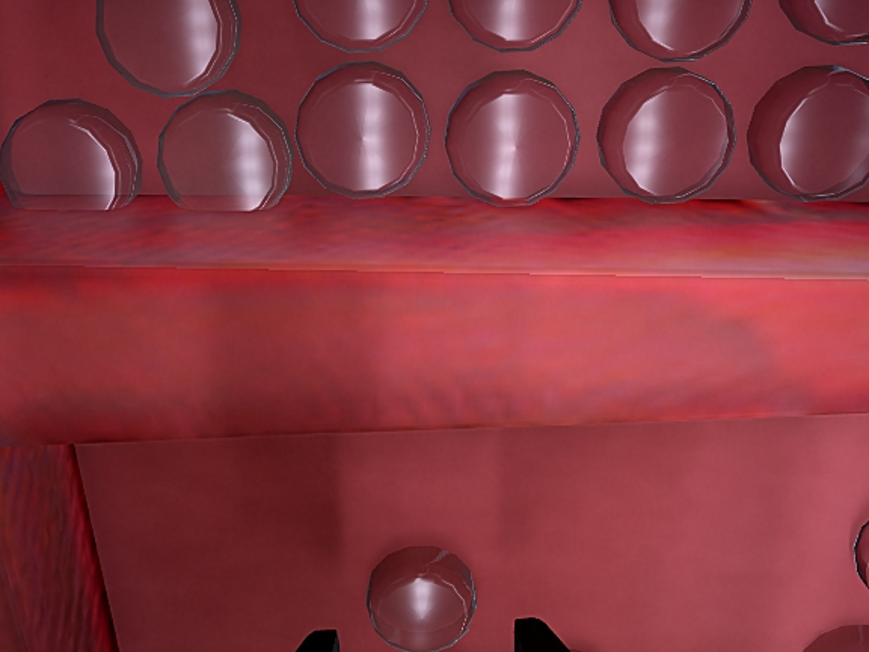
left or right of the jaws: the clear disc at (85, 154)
Left
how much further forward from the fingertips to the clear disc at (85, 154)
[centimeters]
Around 1.1 centimeters
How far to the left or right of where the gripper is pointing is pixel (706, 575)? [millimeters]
Right by 38 millimeters
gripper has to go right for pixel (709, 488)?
Yes
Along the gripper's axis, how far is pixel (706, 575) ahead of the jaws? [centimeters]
Around 1.8 centimeters
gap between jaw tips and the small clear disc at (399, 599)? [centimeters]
Around 1.2 centimeters
